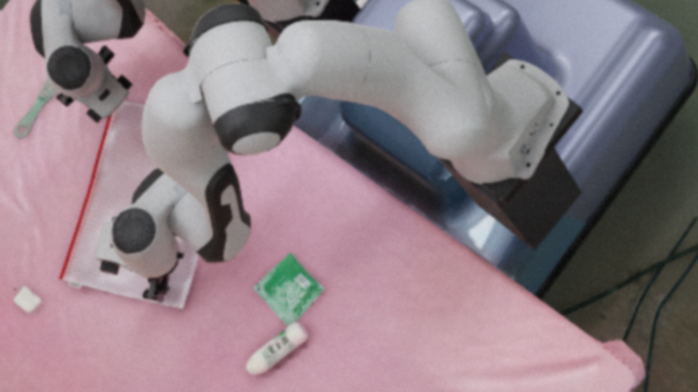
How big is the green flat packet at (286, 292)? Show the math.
Real span ≈ 8.7 cm
Edges: (270, 307), (308, 272)
Span in pixels = sqrt((308 - 270)^2 + (307 - 272)^2) = 52 px
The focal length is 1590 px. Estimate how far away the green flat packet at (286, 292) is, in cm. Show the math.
Distance = focal length * real span / span in pixels = 1590 * 8.7 / 52 = 266.0 cm
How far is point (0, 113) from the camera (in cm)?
296.9
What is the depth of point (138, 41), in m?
2.946
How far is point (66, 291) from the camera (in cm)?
281.2
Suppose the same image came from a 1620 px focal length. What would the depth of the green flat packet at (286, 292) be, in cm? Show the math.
Distance = focal length * real span / span in pixels = 1620 * 8.7 / 52 = 271.0 cm
